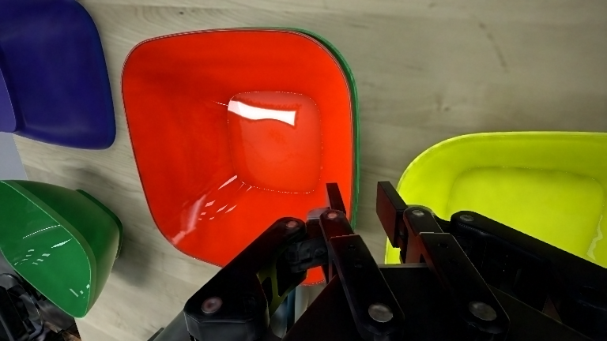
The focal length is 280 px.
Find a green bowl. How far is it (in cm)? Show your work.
Location: (61, 260)
Edge pixels: (21, 276), (85, 191)
Apparent size = sqrt((85 - 21)**2 + (276 - 191)**2) = 106 px
True size ~ 17.9 cm
Distance from the camera = focal length * true size / apparent size = 280 * 17.9 / 106 = 47.3 cm
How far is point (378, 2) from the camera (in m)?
0.22
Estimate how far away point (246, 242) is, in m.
0.28
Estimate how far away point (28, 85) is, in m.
0.31
